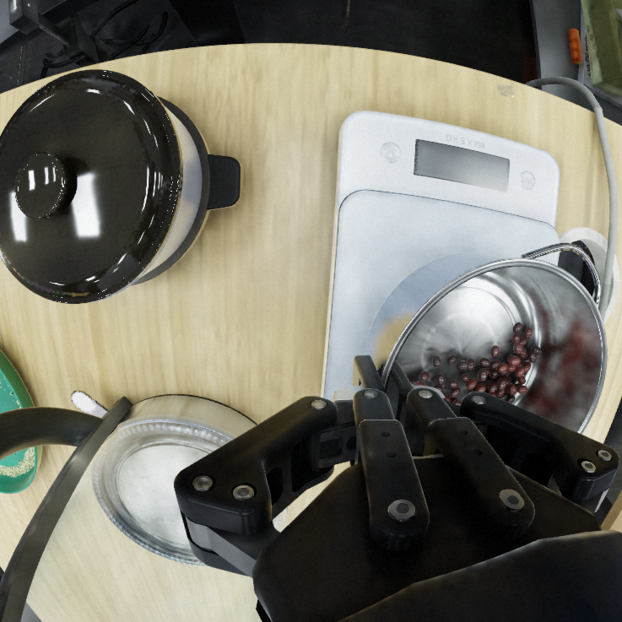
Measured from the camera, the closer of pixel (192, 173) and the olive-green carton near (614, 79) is pixel (192, 173).
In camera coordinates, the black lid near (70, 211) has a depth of 15 centimetres.
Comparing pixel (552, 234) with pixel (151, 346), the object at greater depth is pixel (151, 346).
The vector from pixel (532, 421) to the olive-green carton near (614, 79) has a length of 115 centimetres.
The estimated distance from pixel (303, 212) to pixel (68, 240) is 14 centimetres.
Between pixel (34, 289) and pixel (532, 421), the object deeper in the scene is pixel (34, 289).
